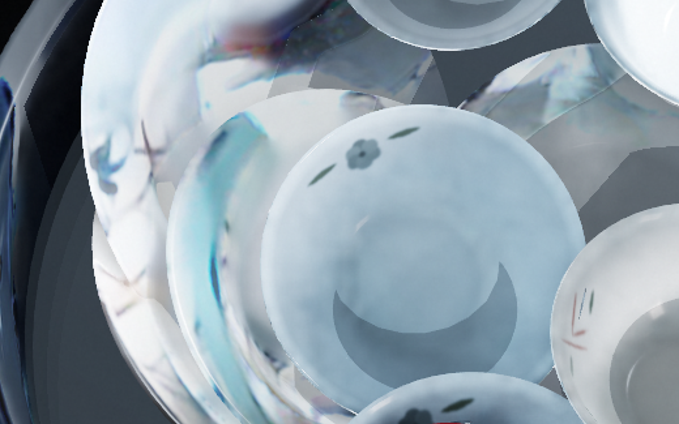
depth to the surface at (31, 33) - 1.29 meters
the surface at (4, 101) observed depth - 1.28 meters
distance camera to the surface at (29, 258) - 1.31 meters
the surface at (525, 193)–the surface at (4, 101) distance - 0.25 meters
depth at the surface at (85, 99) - 1.25 meters
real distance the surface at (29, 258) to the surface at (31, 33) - 0.11 meters
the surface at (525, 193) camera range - 1.29 meters
